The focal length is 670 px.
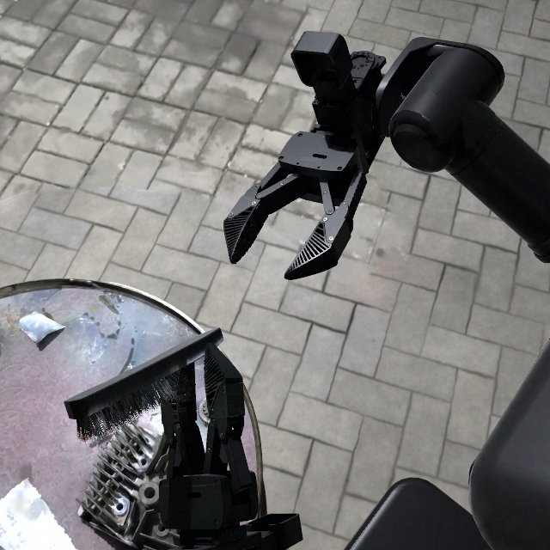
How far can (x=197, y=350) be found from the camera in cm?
65.3

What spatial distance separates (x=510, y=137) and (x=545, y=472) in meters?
0.53

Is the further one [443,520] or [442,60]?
[443,520]

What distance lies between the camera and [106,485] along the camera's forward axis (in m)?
0.81

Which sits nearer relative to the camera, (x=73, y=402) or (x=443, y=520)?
(x=73, y=402)

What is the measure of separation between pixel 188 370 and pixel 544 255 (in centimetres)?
39.7

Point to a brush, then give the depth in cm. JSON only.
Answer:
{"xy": [121, 395], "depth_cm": 56.1}

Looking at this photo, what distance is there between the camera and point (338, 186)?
27.33 inches

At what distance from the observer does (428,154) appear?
67.4cm

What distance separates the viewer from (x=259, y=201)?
682 millimetres

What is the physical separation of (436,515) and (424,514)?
0.087 ft

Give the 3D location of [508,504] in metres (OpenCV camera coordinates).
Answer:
(0.078, 0.077, 0.223)

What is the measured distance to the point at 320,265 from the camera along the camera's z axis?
62.9cm

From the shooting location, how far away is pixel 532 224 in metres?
0.69

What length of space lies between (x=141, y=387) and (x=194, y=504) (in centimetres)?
12.8

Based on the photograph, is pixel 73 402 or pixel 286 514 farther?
pixel 286 514

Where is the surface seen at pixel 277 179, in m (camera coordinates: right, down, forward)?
(0.002, -0.102, 0.713)

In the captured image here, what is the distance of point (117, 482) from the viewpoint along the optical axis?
812 mm
